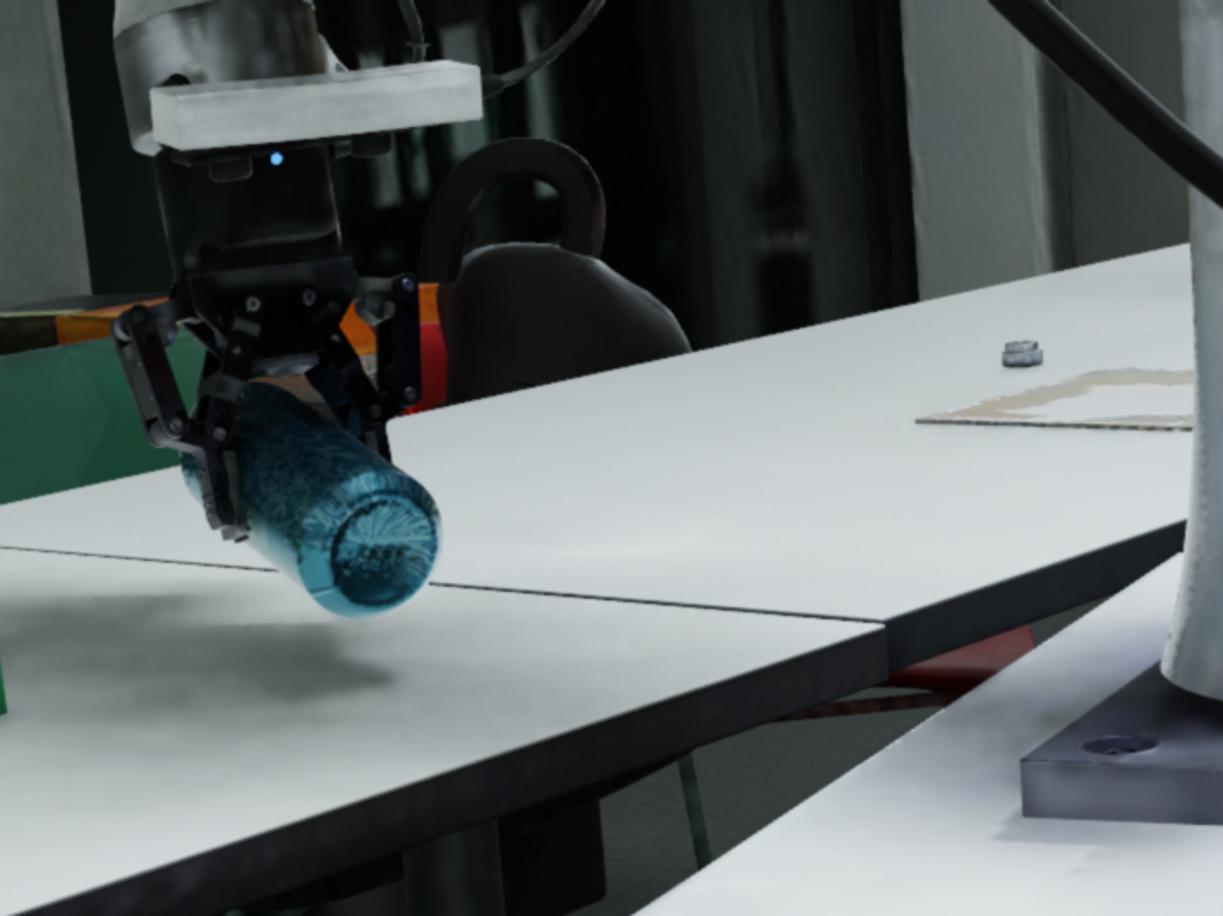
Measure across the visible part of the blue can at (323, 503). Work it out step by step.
Real size ≈ 6.4 cm
Opposite edges: (277, 569), (365, 444)
Apparent size = √((365 − 277)² + (569 − 444)²) = 153 px
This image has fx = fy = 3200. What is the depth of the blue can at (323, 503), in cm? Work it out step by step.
Depth = focal length × real size / apparent size = 3200 × 6.4 / 153 = 133.9 cm
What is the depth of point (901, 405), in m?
2.02
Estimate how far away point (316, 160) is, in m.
1.37
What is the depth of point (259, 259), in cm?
137.2
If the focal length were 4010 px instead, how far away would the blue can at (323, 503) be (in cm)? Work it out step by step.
Depth = focal length × real size / apparent size = 4010 × 6.4 / 153 = 167.7 cm
